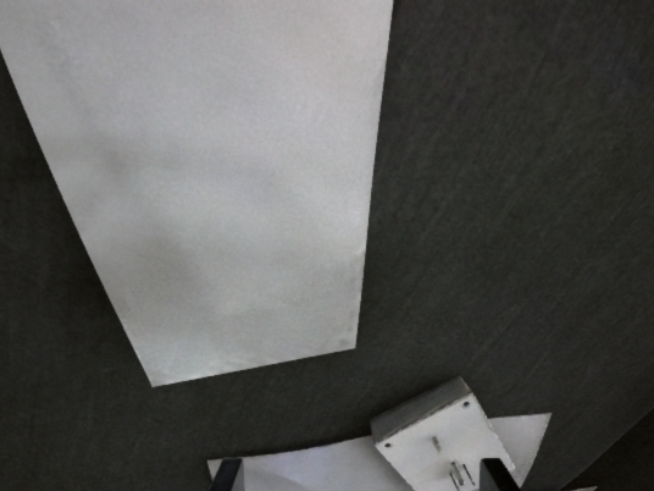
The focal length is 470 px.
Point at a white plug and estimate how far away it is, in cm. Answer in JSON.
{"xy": [437, 464], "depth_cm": 37.0}
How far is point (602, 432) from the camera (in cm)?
41.7
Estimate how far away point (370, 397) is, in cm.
34.4
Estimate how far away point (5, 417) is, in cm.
29.1
